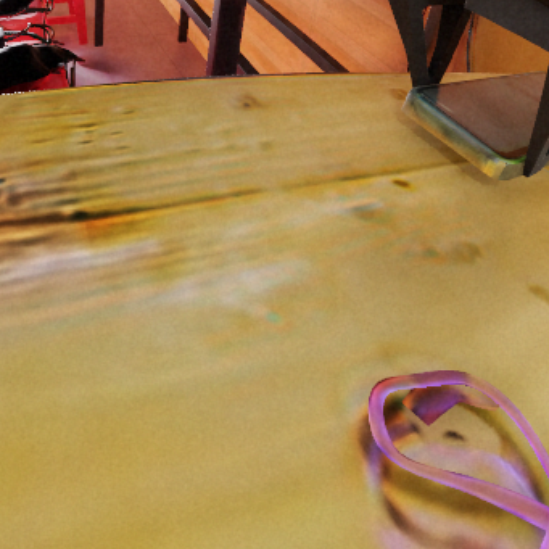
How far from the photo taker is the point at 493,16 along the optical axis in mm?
192

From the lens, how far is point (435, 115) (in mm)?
256

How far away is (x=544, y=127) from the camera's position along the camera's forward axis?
206 mm

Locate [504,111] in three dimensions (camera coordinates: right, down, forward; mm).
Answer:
(134, -89, 271)

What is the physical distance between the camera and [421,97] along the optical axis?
0.865 feet

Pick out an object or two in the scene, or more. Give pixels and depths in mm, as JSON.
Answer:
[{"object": "phone", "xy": [501, 147], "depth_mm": 240}]

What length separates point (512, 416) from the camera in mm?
142

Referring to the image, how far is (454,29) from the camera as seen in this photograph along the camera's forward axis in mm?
262

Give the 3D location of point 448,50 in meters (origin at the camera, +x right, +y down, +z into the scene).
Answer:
(0.102, -0.126, 0.270)

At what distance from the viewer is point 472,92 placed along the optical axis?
0.281 m

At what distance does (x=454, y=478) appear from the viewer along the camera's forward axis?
0.124 metres
